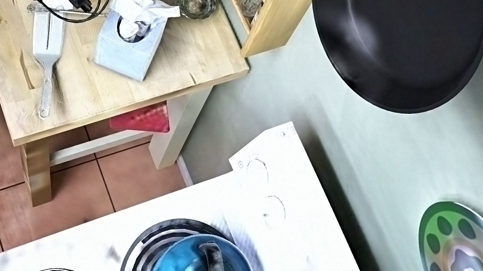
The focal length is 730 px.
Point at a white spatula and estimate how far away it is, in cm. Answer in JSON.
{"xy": [46, 55], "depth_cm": 153.8}
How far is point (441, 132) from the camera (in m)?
1.052
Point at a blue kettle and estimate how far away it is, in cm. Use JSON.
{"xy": [216, 245], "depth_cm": 127.7}
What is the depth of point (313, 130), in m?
1.451
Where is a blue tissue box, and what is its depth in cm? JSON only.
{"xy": [134, 54], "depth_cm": 147.0}
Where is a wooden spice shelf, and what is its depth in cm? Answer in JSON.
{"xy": [275, 32], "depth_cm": 136.7}
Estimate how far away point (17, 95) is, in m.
1.496
